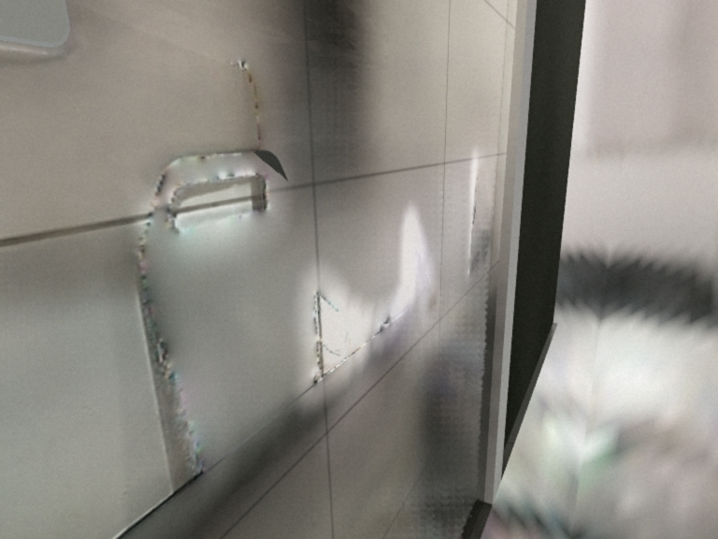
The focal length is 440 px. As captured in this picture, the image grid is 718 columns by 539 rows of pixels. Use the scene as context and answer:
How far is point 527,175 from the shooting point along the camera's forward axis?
1.568 m

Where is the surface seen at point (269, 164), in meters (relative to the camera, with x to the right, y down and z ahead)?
(-0.084, -0.099, 0.409)

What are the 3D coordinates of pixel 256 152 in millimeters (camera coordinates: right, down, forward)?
(-92, -105, 392)

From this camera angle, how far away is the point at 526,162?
4.999ft

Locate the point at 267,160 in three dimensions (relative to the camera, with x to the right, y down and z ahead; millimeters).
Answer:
(-85, -101, 406)

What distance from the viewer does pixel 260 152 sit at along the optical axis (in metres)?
0.396

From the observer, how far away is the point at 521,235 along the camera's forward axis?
1.594 meters

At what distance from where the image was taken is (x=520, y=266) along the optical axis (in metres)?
1.653

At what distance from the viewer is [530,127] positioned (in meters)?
1.509

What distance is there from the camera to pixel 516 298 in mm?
1663

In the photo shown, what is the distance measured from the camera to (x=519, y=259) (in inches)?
63.76

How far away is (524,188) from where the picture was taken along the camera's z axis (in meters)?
1.535
